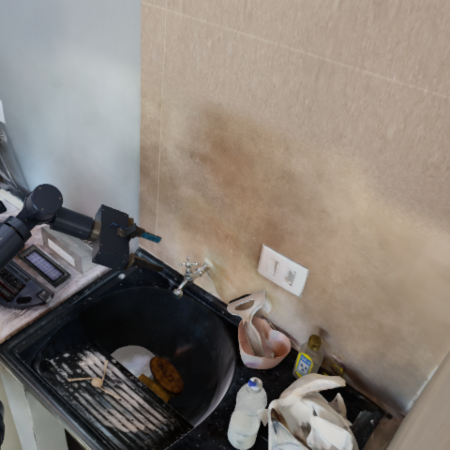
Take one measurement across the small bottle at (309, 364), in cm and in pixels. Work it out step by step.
Actual span ≈ 5.6 cm
Opposite edges: (296, 358), (318, 368)
Span in pixels = √((318 − 296)² + (368 − 358)²) = 24 px
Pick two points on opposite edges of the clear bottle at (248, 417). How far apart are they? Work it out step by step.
Actual span ≈ 5.8 cm
Opposite edges: (232, 413), (260, 421)
Span in pixels = √((260 − 232)² + (421 − 413)²) = 29 px
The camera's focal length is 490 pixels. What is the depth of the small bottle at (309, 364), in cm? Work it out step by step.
Distance = focal length × actual span ÷ span in pixels = 490 × 5.6 ÷ 24 = 114.3 cm
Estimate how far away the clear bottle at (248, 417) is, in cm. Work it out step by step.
Distance = focal length × actual span ÷ span in pixels = 490 × 5.8 ÷ 29 = 98.0 cm
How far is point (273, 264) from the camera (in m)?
1.151
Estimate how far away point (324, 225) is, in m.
1.011
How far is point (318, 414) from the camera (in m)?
1.052
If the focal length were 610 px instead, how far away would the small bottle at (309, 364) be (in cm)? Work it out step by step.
Distance = focal length × actual span ÷ span in pixels = 610 × 5.6 ÷ 24 = 142.3 cm
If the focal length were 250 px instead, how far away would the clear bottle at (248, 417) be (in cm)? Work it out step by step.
Distance = focal length × actual span ÷ span in pixels = 250 × 5.8 ÷ 29 = 50.0 cm
